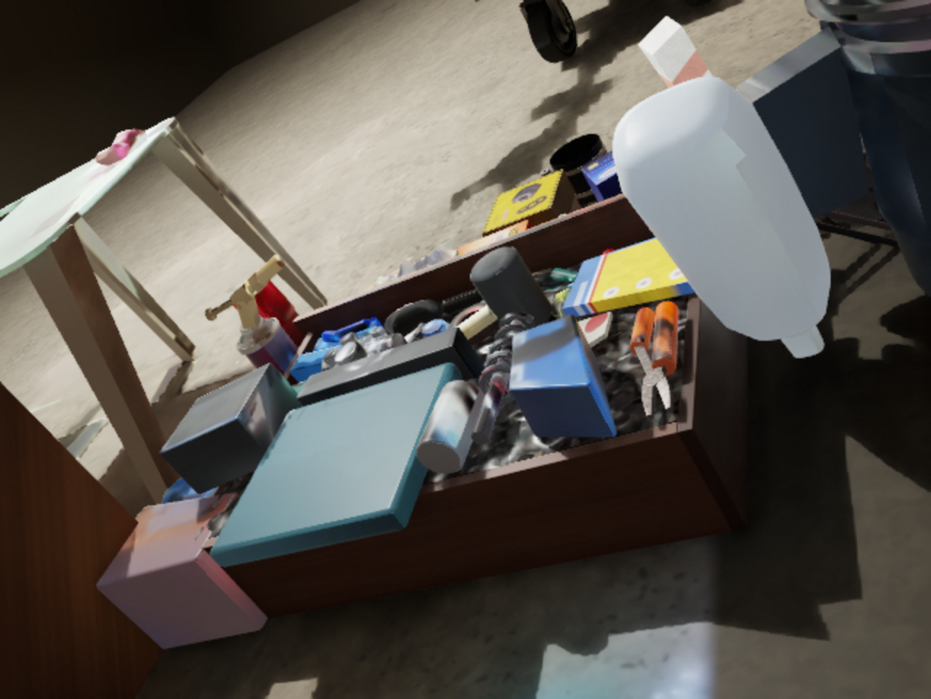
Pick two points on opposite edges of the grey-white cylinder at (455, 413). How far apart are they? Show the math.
Actual span ≈ 9.9 cm
Edges: (433, 471), (469, 381)
Span in the image = √((469 − 433)² + (471 − 381)²) = 97 px
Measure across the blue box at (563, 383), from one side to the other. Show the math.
Actual span ≈ 8.7 cm
Edges: (513, 397), (600, 373)
Span in the image = √((600 − 513)² + (397 − 373)²) = 90 px
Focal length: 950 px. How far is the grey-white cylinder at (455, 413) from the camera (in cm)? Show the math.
Depth = focal length × actual span ÷ span in the image = 950 × 9.9 ÷ 97 = 97.0 cm
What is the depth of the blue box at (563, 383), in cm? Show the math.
Depth = focal length × actual span ÷ span in the image = 950 × 8.7 ÷ 90 = 91.8 cm
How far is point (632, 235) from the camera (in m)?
1.178
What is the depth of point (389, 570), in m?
1.013
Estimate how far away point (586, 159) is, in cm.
152.2
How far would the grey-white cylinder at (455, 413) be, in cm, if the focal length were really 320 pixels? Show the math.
Depth = focal length × actual span ÷ span in the image = 320 × 9.9 ÷ 97 = 32.7 cm
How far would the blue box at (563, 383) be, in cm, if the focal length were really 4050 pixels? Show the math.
Depth = focal length × actual span ÷ span in the image = 4050 × 8.7 ÷ 90 = 391.5 cm
